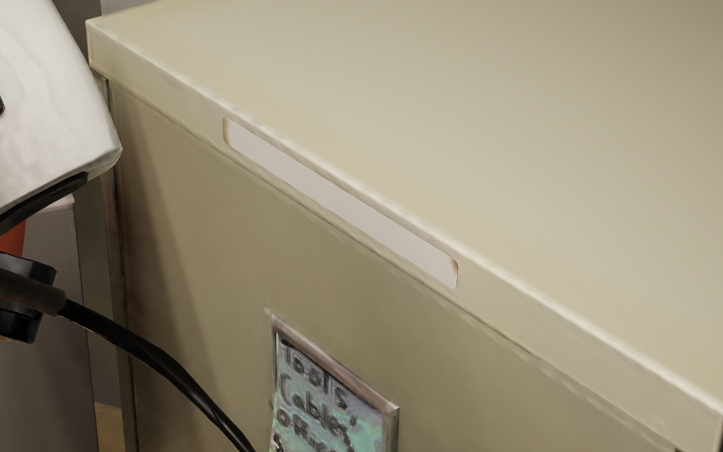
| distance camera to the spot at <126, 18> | 25.8in |
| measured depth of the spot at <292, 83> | 23.5in |
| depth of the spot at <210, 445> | 27.7in |
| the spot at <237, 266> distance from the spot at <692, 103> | 8.6in |
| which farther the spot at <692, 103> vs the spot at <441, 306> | the spot at <692, 103> |
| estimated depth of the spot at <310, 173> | 21.4in |
